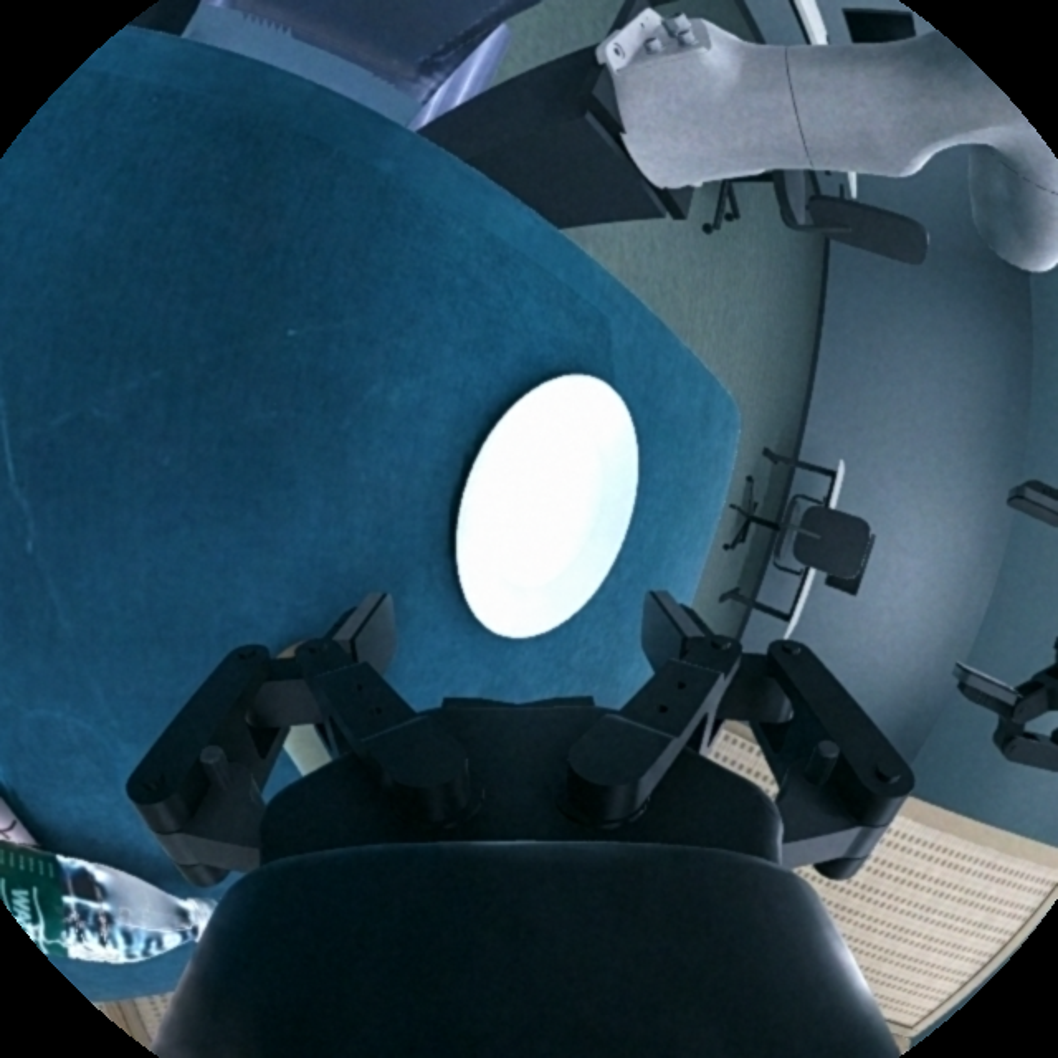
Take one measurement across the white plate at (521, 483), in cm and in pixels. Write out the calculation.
True size ≈ 19.8 cm
Edges: (503, 636), (590, 377)
Apparent size = sqrt((590 - 503)^2 + (636 - 377)^2) = 273 px
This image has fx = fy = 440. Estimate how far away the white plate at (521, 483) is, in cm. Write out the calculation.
Distance = focal length * true size / apparent size = 440 * 19.8 / 273 = 31.9 cm
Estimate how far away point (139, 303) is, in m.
0.11
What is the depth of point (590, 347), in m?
0.32
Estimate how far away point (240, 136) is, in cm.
10.7
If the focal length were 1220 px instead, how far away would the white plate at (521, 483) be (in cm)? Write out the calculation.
Distance = focal length * true size / apparent size = 1220 * 19.8 / 273 = 88.5 cm
